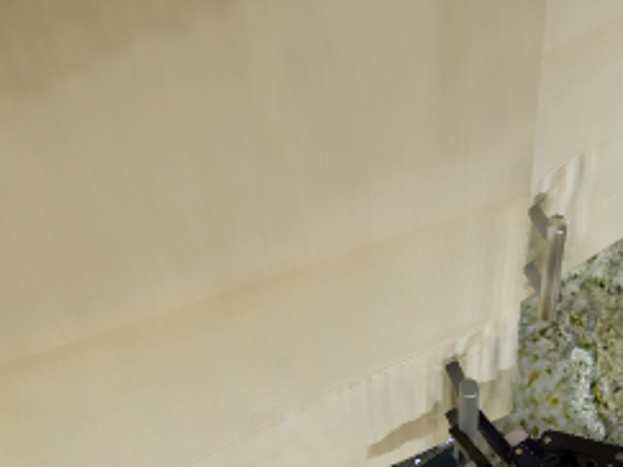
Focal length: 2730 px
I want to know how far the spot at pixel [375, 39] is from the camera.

By my estimate, the spot at pixel [375, 39] is 1.07 m from the camera.

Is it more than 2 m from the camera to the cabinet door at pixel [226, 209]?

no

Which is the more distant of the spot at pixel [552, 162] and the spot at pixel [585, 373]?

Of the spot at pixel [552, 162] and the spot at pixel [585, 373], the one sitting further away is the spot at pixel [585, 373].

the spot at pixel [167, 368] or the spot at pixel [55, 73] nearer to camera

Looking at the spot at pixel [167, 368] and the spot at pixel [55, 73], what sits nearer the lens is the spot at pixel [55, 73].

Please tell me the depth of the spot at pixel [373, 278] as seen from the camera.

The image puts the spot at pixel [373, 278] at a depth of 1.39 m.

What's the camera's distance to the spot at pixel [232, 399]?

The camera depth at the spot at pixel [232, 399] is 1.50 m.

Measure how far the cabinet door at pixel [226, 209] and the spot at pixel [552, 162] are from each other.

The cabinet door at pixel [226, 209] and the spot at pixel [552, 162] sit about 0.45 m from each other.

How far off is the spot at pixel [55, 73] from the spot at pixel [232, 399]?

As the crow flies, the spot at pixel [232, 399] to the spot at pixel [55, 73] is 0.55 m.

